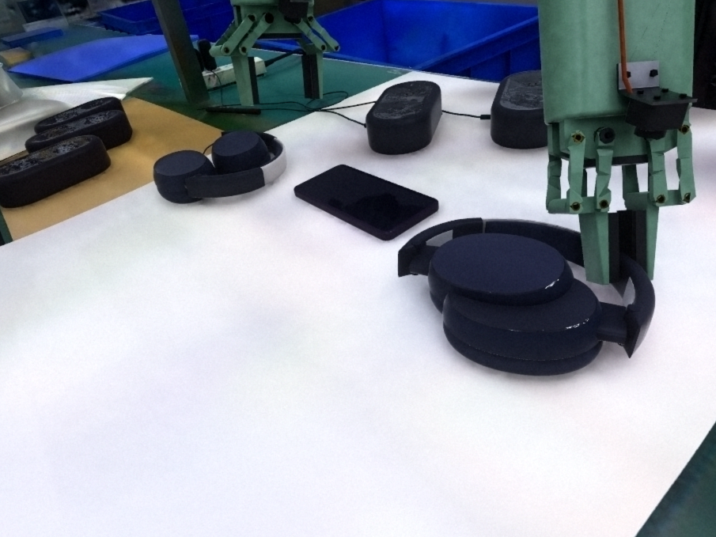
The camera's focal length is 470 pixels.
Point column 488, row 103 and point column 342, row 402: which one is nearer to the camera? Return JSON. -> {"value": "point column 342, row 402"}
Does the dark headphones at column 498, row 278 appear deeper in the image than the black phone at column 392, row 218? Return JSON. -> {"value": false}
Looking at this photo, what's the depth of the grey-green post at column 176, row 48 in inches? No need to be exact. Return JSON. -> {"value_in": 36}
